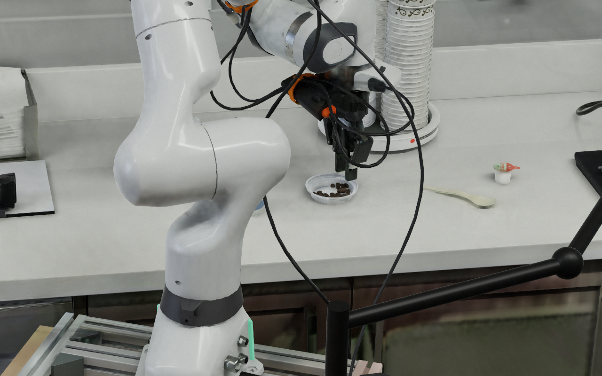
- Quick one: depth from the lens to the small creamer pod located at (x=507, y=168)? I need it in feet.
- 10.7 feet
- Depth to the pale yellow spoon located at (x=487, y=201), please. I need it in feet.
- 10.5 feet
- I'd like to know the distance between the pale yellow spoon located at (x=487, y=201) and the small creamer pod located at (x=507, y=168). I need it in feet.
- 0.3 feet
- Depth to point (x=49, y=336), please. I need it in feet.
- 9.1 feet
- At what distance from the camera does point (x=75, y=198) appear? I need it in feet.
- 10.4 feet
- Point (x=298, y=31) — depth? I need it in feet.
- 9.8 feet
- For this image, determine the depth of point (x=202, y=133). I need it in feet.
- 8.3 feet
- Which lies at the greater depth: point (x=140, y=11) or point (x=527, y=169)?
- point (x=527, y=169)
